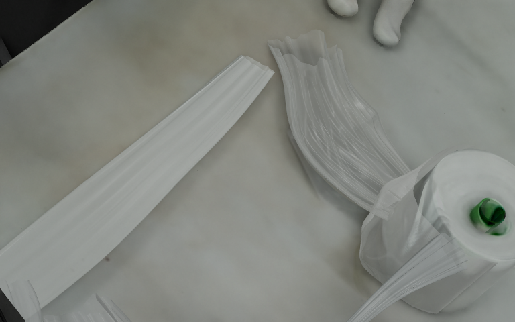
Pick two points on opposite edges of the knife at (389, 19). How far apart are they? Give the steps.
Physical size ≈ 2.9 cm
Edges: (376, 14), (400, 23)
Size in pixels = sqrt((400 - 376)^2 + (23 - 14)^2) = 26 px
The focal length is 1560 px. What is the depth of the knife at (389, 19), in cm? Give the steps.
Distance from the camera = focal length * physical size / size in pixels = 1560 * 2.9 / 26 = 174.0 cm
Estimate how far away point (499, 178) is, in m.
1.525
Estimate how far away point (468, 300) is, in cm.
154.2
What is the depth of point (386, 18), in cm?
169.9
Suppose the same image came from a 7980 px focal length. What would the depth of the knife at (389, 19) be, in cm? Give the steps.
Distance from the camera = focal length * physical size / size in pixels = 7980 * 2.9 / 26 = 890.1 cm
